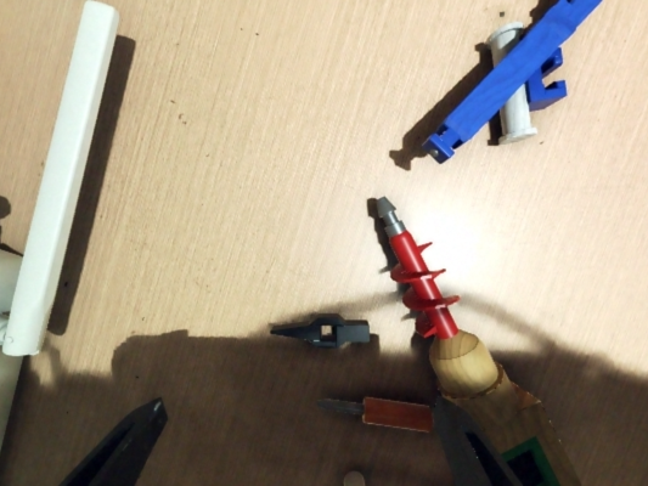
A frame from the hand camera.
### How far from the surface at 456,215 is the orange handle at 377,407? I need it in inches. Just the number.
4.2

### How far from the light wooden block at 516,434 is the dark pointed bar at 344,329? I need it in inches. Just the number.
3.3

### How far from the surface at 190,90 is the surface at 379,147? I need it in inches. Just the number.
4.1

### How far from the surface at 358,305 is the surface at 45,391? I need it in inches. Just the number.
7.3

